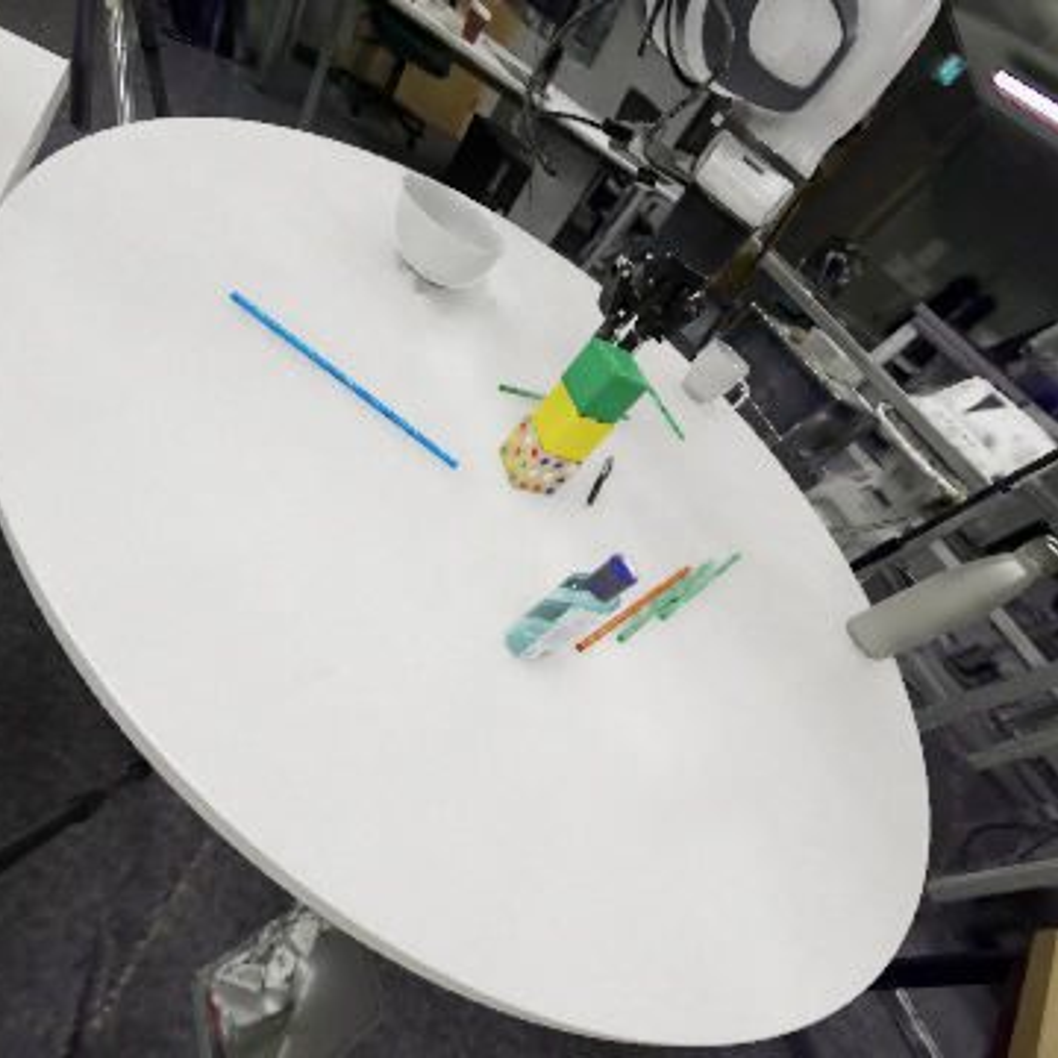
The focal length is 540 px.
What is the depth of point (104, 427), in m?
0.34
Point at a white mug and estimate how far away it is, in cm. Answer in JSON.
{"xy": [700, 374], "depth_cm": 100.9}
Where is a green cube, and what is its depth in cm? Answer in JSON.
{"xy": [609, 368], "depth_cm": 45.7}
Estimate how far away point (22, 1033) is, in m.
0.65
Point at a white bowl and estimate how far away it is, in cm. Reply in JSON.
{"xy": [454, 245], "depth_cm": 64.2}
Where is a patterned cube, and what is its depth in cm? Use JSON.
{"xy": [527, 468], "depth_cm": 52.8}
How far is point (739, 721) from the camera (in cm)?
52.6
